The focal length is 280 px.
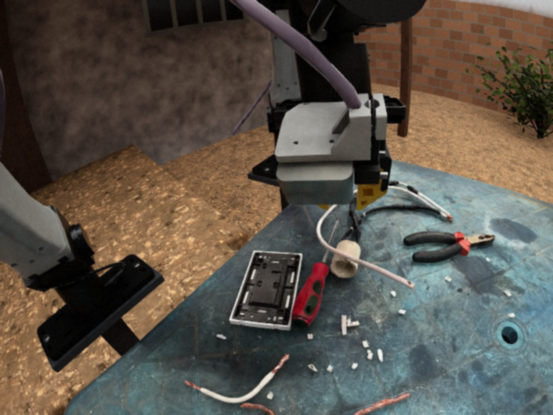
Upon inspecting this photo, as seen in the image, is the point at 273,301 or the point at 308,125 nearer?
the point at 308,125

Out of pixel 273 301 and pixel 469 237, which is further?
pixel 469 237

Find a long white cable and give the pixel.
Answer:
(403, 281)

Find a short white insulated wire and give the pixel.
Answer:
(219, 398)

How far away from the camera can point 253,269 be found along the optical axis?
1.242 ft

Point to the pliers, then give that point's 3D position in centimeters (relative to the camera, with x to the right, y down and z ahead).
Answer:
[455,239], at (27.1, 4.8, 36.2)

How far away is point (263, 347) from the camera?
0.919 ft

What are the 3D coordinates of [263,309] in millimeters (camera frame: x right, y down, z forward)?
(-15, 120, 315)

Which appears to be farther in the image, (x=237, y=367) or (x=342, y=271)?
(x=342, y=271)

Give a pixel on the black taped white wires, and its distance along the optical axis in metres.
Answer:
[399, 206], 0.459 metres

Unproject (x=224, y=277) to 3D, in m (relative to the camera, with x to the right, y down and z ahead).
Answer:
(-0.072, 0.096, 0.375)

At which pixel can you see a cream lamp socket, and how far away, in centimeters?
(347,271), 35.6 centimeters

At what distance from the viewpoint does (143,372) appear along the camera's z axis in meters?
0.25

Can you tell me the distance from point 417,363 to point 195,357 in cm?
24.2

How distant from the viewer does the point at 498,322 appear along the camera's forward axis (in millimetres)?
249

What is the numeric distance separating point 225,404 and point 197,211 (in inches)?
45.37

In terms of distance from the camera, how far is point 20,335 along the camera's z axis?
69.3 cm

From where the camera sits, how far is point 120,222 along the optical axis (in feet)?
4.25

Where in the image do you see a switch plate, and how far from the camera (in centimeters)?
(271, 309), 31.3 centimeters

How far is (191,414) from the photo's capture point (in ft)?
0.71

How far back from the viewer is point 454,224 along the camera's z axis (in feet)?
1.35

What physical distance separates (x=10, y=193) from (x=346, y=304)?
0.35m

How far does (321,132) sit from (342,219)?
12.78 inches
